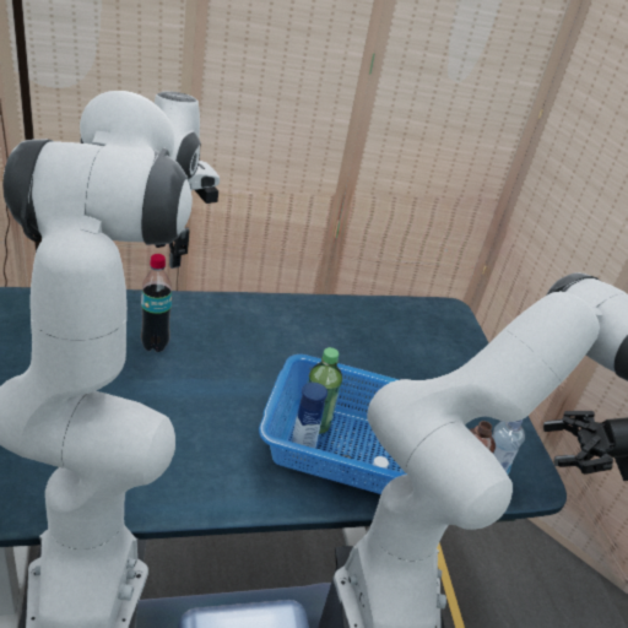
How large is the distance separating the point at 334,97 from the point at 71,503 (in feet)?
4.86

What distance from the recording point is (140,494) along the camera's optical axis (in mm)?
1311

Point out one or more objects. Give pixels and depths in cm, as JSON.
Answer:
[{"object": "dark drink bottle", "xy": [162, 294], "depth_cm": 152.2}]

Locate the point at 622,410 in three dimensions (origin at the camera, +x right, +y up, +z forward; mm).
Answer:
(873, -272, 2035)

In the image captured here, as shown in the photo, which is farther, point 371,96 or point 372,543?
point 371,96

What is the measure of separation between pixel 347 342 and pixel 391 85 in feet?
2.67

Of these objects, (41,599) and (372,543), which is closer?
(41,599)

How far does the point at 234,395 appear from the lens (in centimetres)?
155.5

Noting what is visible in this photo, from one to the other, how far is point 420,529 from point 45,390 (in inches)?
22.29

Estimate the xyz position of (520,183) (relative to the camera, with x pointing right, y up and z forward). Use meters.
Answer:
(0.635, 0.401, 2.211)

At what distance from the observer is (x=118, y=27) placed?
6.407 feet

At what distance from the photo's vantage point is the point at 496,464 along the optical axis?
983mm

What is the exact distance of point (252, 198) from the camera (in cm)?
230.2

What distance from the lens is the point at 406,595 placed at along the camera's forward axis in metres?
1.12

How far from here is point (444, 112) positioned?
2.12 m

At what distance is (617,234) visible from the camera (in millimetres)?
1904

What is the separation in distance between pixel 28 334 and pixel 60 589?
2.340ft

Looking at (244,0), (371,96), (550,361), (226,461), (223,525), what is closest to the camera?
(550,361)
